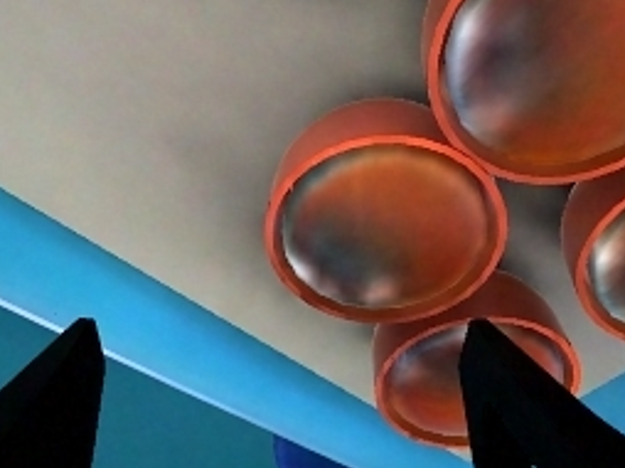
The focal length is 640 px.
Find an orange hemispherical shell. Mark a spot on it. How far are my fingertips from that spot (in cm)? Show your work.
Where the fingertips would meet: at (282, 340), depth ≈ 12.4 cm
Orange hemispherical shell: at (392, 200), depth ≈ 14.3 cm
Forward = object depth − fingertip depth = 14.3 − 12.4 = 1.9 cm
Right of the fingertips ≈ 2.5 cm
Down from the fingertips ≈ -2.8 cm
Distance = √(forward² + right² + down²) = √(1.9² + 2.5² + (-2.8)²) = 4.2 cm
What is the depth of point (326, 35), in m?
0.159
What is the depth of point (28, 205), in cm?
19.8
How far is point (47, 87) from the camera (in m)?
0.170
